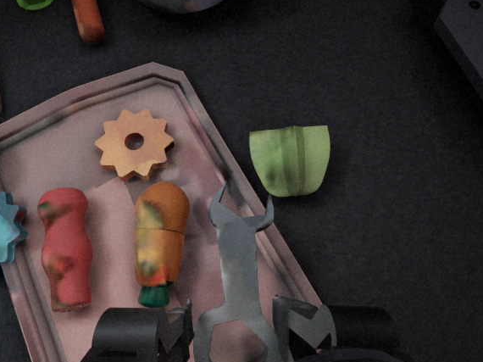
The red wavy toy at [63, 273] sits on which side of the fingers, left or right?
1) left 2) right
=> 1
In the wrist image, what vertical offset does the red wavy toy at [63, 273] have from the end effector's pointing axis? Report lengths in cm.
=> up 1.4 cm
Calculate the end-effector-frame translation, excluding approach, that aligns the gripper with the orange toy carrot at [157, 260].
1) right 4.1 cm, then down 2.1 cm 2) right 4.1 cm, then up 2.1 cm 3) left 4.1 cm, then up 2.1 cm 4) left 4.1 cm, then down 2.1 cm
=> 3
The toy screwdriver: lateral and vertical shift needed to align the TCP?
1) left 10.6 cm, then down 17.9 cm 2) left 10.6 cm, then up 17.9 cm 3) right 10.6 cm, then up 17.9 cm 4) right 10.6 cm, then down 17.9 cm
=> 2
